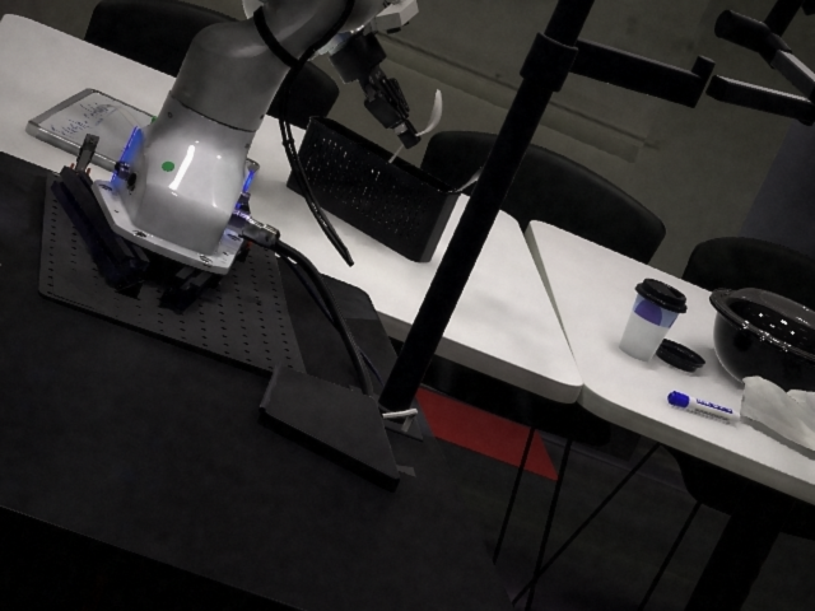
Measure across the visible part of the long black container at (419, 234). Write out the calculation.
True span ~ 25.9 cm
Edges: (300, 146), (444, 231)
Span in pixels = sqrt((444 - 300)**2 + (231 - 146)**2) = 167 px
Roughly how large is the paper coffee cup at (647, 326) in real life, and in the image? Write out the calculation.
True span ~ 8.7 cm
Edges: (633, 357), (657, 305)
Span in pixels = sqrt((657 - 633)**2 + (357 - 305)**2) = 57 px
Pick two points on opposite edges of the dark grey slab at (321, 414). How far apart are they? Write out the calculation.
True span ~ 14.3 cm
Edges: (267, 387), (390, 449)
Span in pixels = sqrt((390 - 267)**2 + (449 - 387)**2) = 138 px
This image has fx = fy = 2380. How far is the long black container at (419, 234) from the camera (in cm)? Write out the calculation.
Depth = focal length * true span / span in pixels = 2380 * 25.9 / 167 = 369.1 cm
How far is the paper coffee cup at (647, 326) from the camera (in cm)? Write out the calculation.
Depth = focal length * true span / span in pixels = 2380 * 8.7 / 57 = 363.3 cm
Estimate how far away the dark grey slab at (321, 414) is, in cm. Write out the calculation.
Depth = focal length * true span / span in pixels = 2380 * 14.3 / 138 = 246.6 cm
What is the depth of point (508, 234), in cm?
388.0
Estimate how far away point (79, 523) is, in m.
1.993
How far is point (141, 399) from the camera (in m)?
2.332
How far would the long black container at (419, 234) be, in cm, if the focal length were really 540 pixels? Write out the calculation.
Depth = focal length * true span / span in pixels = 540 * 25.9 / 167 = 83.7 cm
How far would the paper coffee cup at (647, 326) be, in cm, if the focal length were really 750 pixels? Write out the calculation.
Depth = focal length * true span / span in pixels = 750 * 8.7 / 57 = 114.5 cm
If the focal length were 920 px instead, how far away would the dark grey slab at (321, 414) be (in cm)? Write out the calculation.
Depth = focal length * true span / span in pixels = 920 * 14.3 / 138 = 95.3 cm
